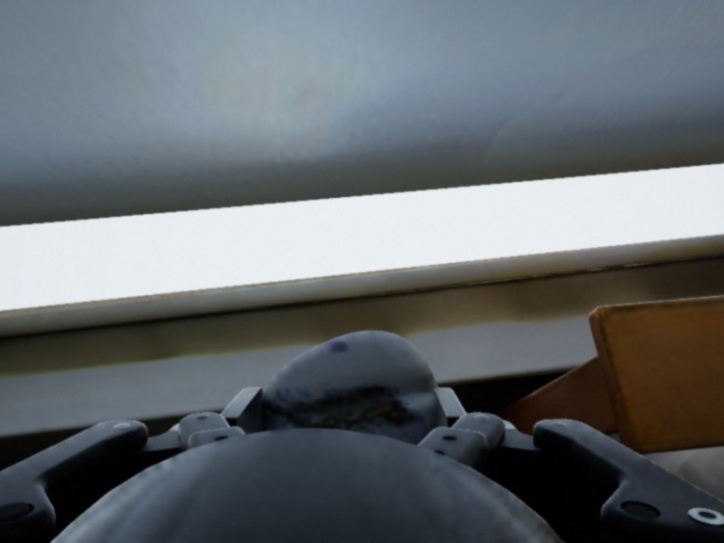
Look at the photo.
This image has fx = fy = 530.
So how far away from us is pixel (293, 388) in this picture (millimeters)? Approximately 166 millimeters.
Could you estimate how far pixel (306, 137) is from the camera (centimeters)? Approximately 19.0 centimeters.
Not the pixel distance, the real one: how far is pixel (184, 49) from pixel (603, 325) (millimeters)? Approximately 203 millimeters.
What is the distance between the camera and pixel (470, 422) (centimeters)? Approximately 13.4 centimeters.
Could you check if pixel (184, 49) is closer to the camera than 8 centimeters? No.
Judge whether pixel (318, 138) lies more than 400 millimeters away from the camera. No.
